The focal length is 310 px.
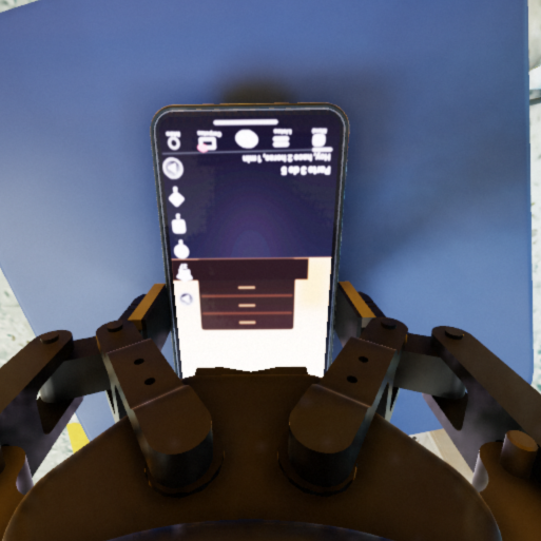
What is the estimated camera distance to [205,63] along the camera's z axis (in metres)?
0.13

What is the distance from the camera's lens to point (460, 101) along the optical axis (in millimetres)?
145

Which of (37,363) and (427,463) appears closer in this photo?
(427,463)

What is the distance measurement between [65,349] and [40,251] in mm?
92

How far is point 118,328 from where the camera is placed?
0.338 feet

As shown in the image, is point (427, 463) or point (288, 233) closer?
point (427, 463)

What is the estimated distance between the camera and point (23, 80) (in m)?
0.13

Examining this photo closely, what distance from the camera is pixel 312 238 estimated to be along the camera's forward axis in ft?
0.43

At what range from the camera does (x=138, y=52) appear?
0.13m

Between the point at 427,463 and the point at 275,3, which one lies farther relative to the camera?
the point at 275,3

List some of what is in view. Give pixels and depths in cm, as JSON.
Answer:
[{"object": "black smartphone", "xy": [217, 197], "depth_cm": 12.4}]

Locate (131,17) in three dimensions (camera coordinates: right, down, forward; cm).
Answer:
(-6.0, -11.0, 12.4)

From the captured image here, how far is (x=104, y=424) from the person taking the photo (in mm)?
200

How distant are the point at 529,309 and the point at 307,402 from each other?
0.18m

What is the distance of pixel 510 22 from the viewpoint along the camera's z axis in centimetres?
13.4

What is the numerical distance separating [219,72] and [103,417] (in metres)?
0.21

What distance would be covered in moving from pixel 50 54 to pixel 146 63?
1.68 inches

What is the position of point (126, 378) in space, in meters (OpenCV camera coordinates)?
(-0.035, 0.025, 0.075)
